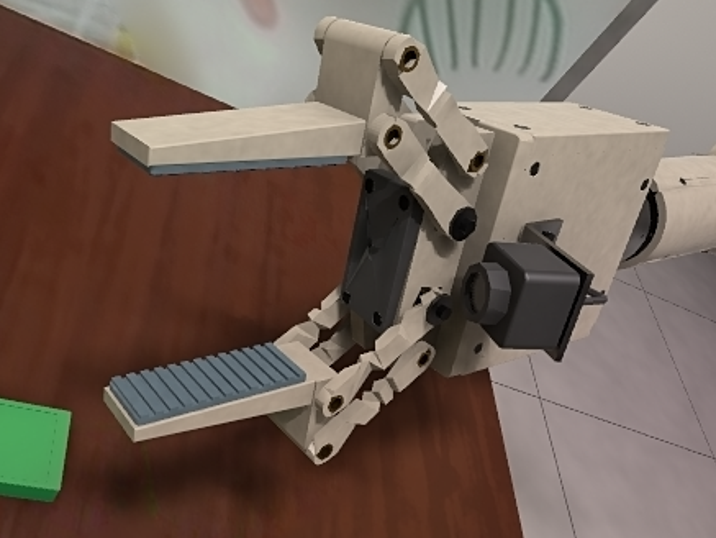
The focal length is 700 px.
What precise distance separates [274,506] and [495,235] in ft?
0.504

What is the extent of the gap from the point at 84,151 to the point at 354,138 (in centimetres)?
23.7

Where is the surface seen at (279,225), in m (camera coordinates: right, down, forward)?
(-0.049, -0.025, 0.410)

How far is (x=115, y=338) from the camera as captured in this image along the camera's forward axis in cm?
29.8

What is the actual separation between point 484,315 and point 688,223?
14.1 centimetres

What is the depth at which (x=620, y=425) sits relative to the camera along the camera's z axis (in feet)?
6.021

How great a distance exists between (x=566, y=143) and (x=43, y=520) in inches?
8.47

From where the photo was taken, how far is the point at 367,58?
173mm

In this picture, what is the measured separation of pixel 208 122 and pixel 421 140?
0.075 m

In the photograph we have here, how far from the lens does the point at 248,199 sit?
40.9 centimetres

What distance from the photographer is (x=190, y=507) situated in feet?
0.880

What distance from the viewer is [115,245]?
33.2cm

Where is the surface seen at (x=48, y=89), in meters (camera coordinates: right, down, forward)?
(-0.174, -0.100, 0.376)

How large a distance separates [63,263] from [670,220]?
25.5 centimetres

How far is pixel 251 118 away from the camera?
6.58 inches

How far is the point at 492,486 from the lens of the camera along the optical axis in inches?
14.55

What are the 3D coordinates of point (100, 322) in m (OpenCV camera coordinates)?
(-0.116, 0.024, 0.299)

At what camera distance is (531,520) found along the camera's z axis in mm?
1448
